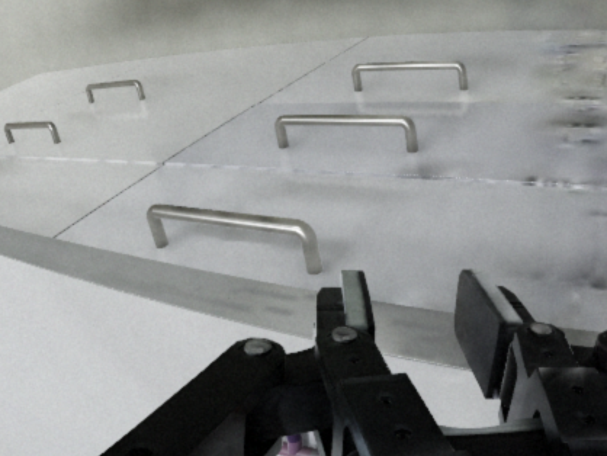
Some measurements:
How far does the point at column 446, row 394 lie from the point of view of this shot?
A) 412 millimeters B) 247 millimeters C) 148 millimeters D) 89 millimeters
B
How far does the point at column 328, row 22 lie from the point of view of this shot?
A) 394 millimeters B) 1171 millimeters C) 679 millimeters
B
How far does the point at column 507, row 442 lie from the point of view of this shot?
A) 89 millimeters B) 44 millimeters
A
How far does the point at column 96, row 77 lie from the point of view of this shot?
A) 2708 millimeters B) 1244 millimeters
B
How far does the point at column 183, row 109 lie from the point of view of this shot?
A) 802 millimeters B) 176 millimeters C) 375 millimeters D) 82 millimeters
A
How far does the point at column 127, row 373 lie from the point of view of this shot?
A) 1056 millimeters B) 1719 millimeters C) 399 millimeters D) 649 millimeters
C
